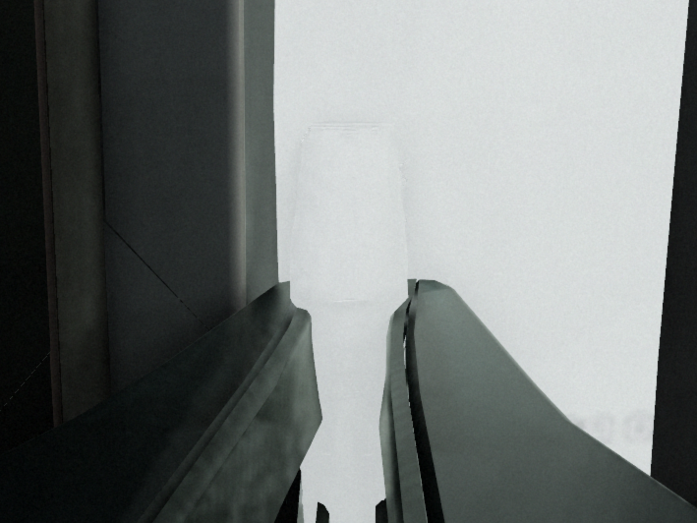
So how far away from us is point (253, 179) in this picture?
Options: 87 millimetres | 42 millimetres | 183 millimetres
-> 87 millimetres
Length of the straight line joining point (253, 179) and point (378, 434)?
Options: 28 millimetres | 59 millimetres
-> 28 millimetres
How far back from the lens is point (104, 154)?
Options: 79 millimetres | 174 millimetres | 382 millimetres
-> 79 millimetres
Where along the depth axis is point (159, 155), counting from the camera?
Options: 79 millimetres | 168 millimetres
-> 79 millimetres
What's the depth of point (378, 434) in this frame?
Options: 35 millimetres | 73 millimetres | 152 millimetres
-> 73 millimetres
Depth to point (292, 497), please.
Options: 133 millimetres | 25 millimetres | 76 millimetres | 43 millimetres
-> 76 millimetres
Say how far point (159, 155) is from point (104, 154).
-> 5 millimetres.
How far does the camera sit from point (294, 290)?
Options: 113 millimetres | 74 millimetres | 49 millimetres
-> 74 millimetres
